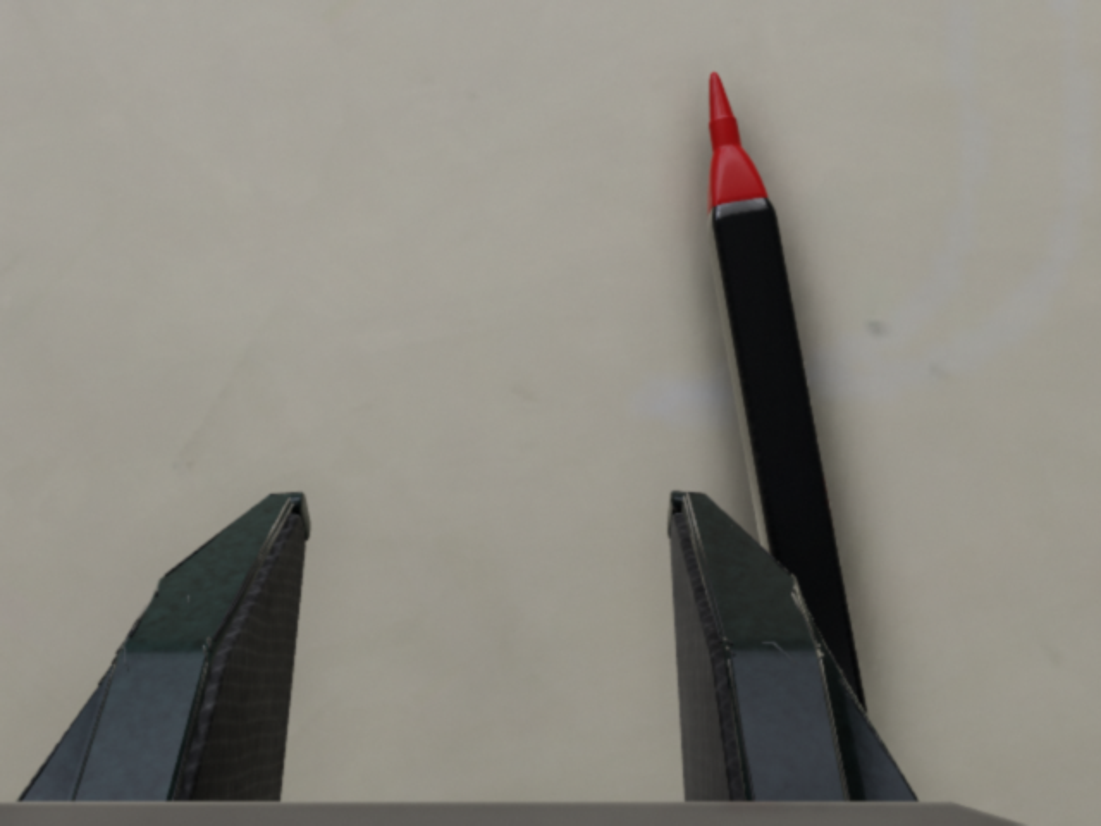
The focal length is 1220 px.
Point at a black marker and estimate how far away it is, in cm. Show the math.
Position in the image: (764, 343)
Opposite edges: (736, 403), (808, 390)
Size in pixels = sqrt((808 - 736)^2 + (403 - 390)^2) = 73 px
Physical size: about 1.1 cm
Depth = focal length * physical size / size in pixels = 1220 * 1.1 / 73 = 18.4 cm
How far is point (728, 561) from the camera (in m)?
0.11
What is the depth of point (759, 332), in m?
0.18
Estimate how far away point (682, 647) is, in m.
0.12
